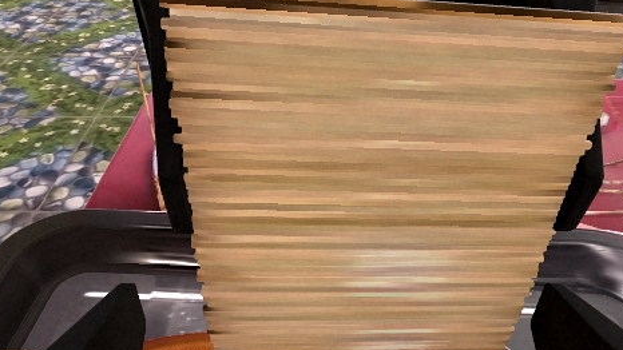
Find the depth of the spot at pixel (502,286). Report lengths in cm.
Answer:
10
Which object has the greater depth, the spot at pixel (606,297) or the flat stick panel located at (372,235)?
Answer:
spot at pixel (606,297)
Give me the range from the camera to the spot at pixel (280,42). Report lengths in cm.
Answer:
7
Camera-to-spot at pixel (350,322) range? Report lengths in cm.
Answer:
11
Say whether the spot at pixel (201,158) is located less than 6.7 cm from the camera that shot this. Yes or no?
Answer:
No.
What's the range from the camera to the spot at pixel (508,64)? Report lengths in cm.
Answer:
8
